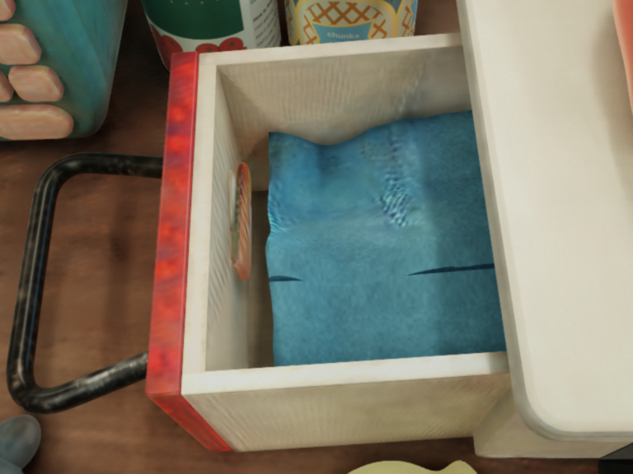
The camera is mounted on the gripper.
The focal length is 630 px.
Query: Depth reading at the wooden drawer seen at column 297, row 91? I need it in centimetres.
Result: 22.0 cm
Query: Estimate the camera's range to the spot at pixel column 189, row 92. I need it in centimetres.
Result: 20.1 cm
Query: Compute the depth of the spot at pixel column 70, row 220 in camera coordinates. I need it in centimetres.
Result: 28.1 cm
Query: Calculate the distance from the spot at pixel column 535, row 262 to the wooden drawer seen at column 297, row 91. I need it in centimetres.
Result: 10.7 cm
Query: How much farther off is the spot at pixel column 13, row 41 than the spot at pixel column 510, row 169? I need it in centimetres.
Result: 7.0 cm
Query: How much is the distance from the spot at pixel column 70, row 220 to the spot at pixel column 13, row 41? I need it in centimetres.
Result: 8.1 cm
